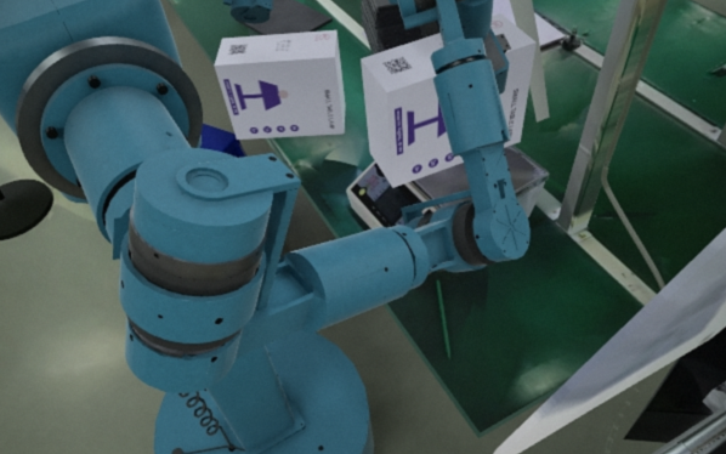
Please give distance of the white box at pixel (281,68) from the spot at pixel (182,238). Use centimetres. 100.3
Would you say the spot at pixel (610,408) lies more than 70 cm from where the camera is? yes
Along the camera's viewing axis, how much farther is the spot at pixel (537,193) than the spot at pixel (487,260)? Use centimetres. 46.4
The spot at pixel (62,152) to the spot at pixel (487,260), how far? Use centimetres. 47.3
